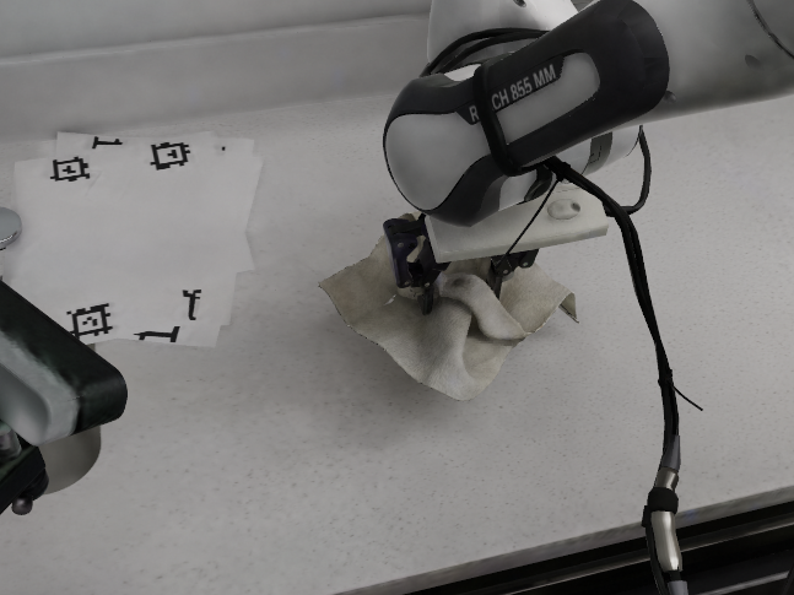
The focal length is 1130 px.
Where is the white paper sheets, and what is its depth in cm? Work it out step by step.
Location: (100, 271)
Opposite edges: (21, 233), (246, 240)
Apparent size = sqrt((246 - 21)^2 + (240 - 233)^2) = 225 px
Physical size: about 22.4 cm
Distance = focal length * physical size / apparent size = 1130 * 22.4 / 225 = 112.5 cm
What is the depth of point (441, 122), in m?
0.682
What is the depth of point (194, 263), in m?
1.137
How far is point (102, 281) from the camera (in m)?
1.110
